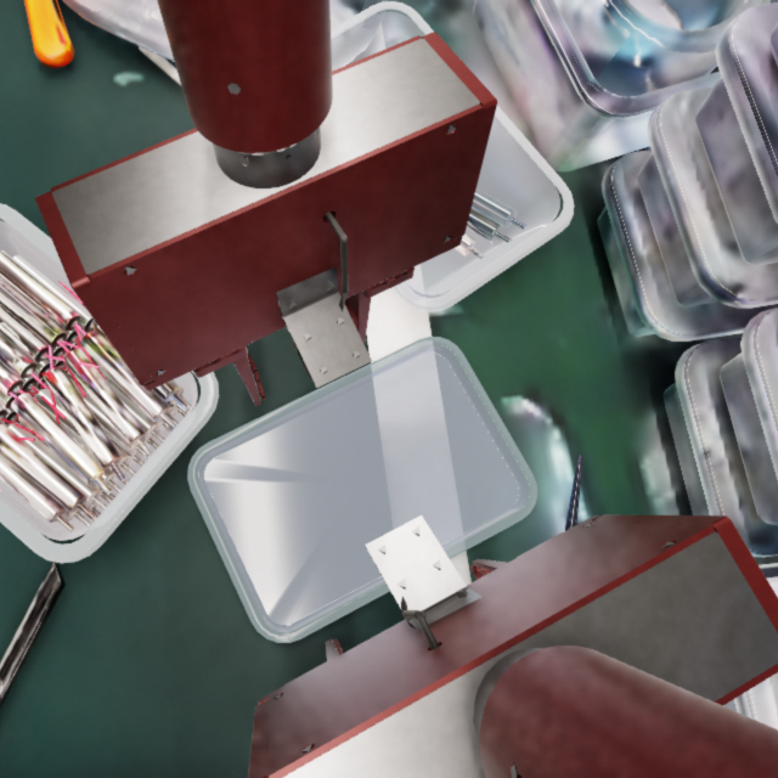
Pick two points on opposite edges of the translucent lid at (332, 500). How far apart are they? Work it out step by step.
Real size ≈ 17.9 cm
Endpoints: (221, 557), (500, 417)
Size in pixels = √((500 − 221)² + (557 − 417)²) = 312 px
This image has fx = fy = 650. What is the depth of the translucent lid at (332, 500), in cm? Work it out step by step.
Depth = focal length × real size ÷ size in pixels = 650 × 17.9 ÷ 312 = 37.3 cm
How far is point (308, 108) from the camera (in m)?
0.19
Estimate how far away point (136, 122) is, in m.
0.43
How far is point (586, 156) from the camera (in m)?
0.41
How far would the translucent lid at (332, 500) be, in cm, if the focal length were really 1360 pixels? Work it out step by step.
Depth = focal length × real size ÷ size in pixels = 1360 × 17.9 ÷ 312 = 78.0 cm
